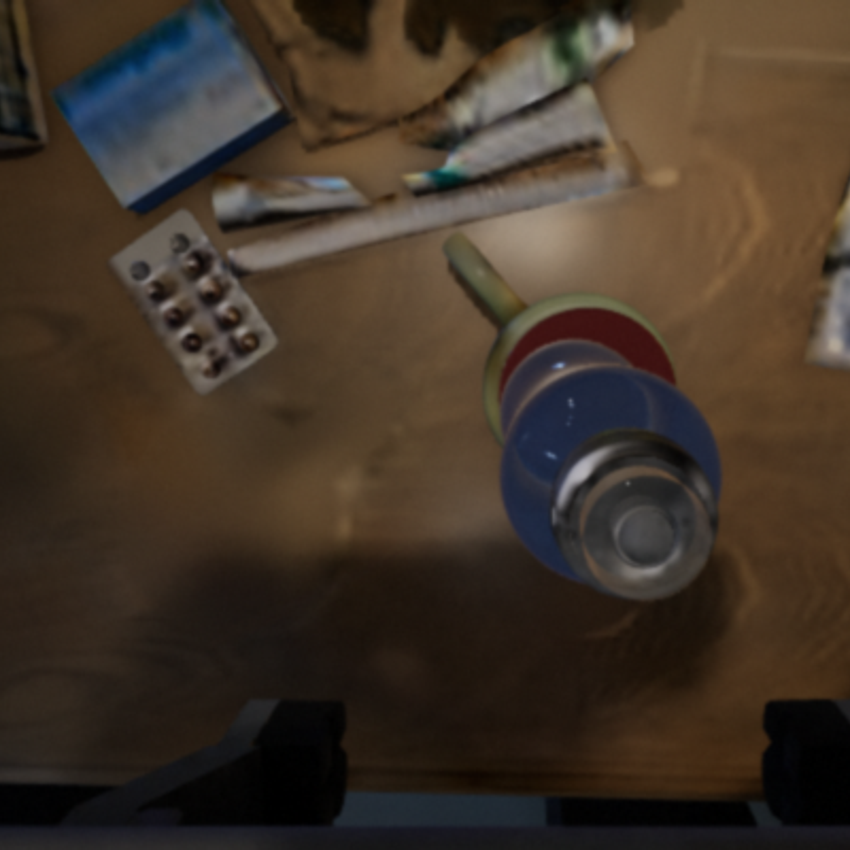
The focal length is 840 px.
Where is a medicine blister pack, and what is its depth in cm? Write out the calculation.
Position in the image: (190, 270)
Opposite edges: (144, 234), (240, 371)
Size in pixels = sqrt((240 - 144)**2 + (371 - 234)**2) = 167 px
Real size ~ 9.6 cm
Distance = focal length * real size / size in pixels = 840 * 9.6 / 167 = 48.3 cm
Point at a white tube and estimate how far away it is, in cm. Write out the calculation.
Position in the image: (547, 130)
Opposite edges: (410, 191), (603, 114)
Size in pixels = sqrt((603 - 410)**2 + (191 - 114)**2) = 208 px
Real size ~ 11.7 cm
Distance = focal length * real size / size in pixels = 840 * 11.7 / 208 = 47.2 cm
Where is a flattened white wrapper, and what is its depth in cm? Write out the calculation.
Position in the image: (502, 79)
Opposite edges: (420, 147), (631, 9)
Size in pixels = sqrt((631 - 420)**2 + (147 - 9)**2) = 252 px
Real size ~ 14.1 cm
Distance = focal length * real size / size in pixels = 840 * 14.1 / 252 = 47.0 cm
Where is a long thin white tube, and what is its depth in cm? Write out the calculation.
Position in the image: (570, 183)
Opposite edges: (229, 255), (639, 161)
Size in pixels = sqrt((639 - 229)**2 + (255 - 161)**2) = 421 px
Real size ~ 24.3 cm
Distance = focal length * real size / size in pixels = 840 * 24.3 / 421 = 48.5 cm
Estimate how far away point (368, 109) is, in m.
0.474
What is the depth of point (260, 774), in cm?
11.8
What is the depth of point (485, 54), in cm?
47.1
